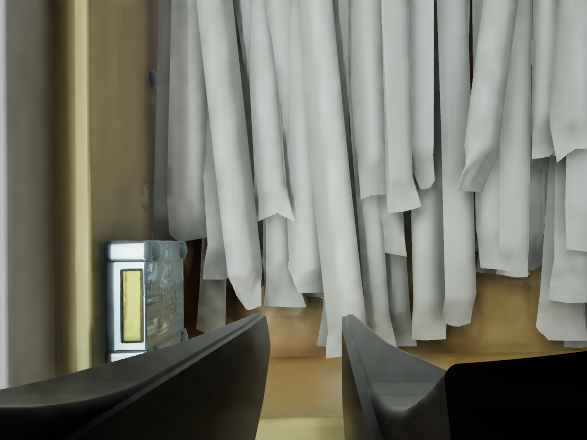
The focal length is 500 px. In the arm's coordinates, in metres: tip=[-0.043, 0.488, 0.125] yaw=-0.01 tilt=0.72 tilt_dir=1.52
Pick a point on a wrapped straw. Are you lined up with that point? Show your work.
Wrapped straw: at (483, 98)
Spot straight below the gripper: (314, 291)
Offset right in the picture ~ 0.066 m
Offset up in the picture ~ 0.078 m
Picture right, in the arm's axes = (cos(yaw), sin(yaw)) = (cos(-0.01), sin(-0.01)) = (1.000, -0.010)
Picture up, in the arm's axes = (-sin(yaw), cos(yaw)) = (0.010, 1.000)
Move = offset right * picture right + offset up * picture up = 0.066 * (1.000, -0.010) + 0.078 * (0.010, 1.000) = (0.067, 0.077) m
New position = tip + move = (-0.043, 0.488) + (0.067, 0.077) = (0.024, 0.565) m
Length of the move = sqrt(0.067**2 + 0.077**2) = 0.102 m
Lined up (within 0.02 m)? 0.102 >= 0.02, so no
